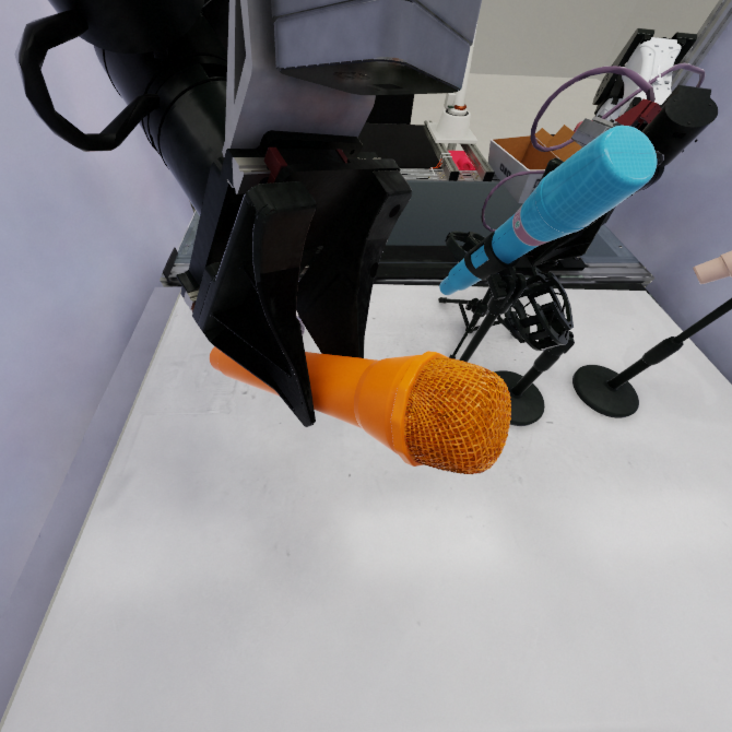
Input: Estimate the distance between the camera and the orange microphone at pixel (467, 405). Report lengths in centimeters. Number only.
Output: 11.0
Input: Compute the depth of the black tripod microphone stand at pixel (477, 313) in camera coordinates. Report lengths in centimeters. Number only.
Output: 58.0
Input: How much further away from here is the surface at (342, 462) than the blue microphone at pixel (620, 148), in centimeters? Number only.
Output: 29.3
